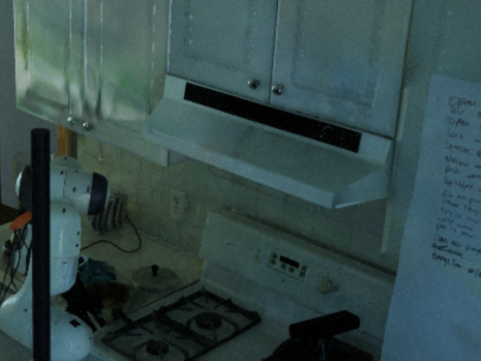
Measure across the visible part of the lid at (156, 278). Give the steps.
Actual size ~ 15.8 cm
Edge pixels: (130, 278), (178, 278)
Size in the image = 178 - 130 = 48 px
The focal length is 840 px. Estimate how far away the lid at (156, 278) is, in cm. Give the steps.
Distance from the camera = focal length * actual size / size in the image = 840 * 15.8 / 48 = 276.5 cm
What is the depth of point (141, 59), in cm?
253.9
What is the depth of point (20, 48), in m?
2.948
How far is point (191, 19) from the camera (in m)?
2.345
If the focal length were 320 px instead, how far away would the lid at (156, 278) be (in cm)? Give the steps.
Distance from the camera = focal length * actual size / size in the image = 320 * 15.8 / 48 = 105.3 cm
